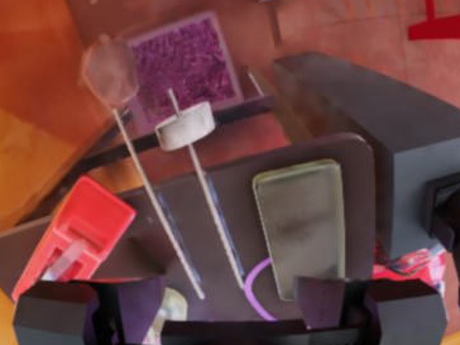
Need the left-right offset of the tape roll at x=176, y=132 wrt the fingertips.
Taken left-right from the claw, the tape roll at x=176, y=132 is located 3.9 cm left.

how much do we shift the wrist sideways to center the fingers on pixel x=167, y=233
The side-to-side move that centers the gripper on pixel x=167, y=233 is 5.7 cm left.

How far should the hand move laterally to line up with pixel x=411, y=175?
The TCP must translate sideways to align with pixel x=411, y=175, by 18.0 cm right.

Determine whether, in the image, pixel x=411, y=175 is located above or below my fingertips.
In the image, pixel x=411, y=175 is above the fingertips.

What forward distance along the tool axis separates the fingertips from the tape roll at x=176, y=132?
Moving straight along its axis, the tool tip reaches the level of the tape roll at x=176, y=132 after 4.1 cm.

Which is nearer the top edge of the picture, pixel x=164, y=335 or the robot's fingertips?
The robot's fingertips are nearer the top of the picture than pixel x=164, y=335.

